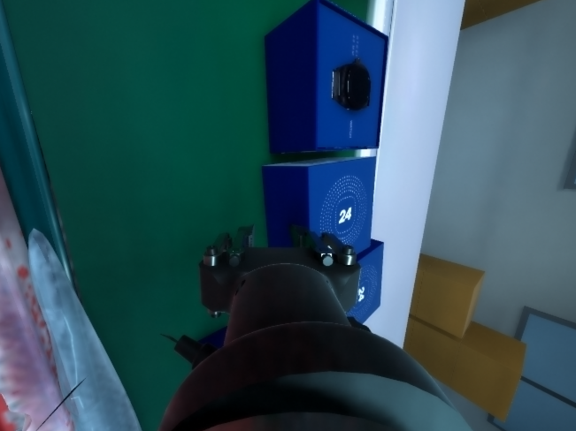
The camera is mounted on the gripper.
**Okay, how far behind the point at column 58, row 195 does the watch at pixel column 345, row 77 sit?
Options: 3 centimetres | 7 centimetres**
7 centimetres

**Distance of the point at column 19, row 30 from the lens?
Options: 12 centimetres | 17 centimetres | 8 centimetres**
12 centimetres

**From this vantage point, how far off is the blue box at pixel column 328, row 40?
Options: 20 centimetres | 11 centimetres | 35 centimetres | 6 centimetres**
20 centimetres

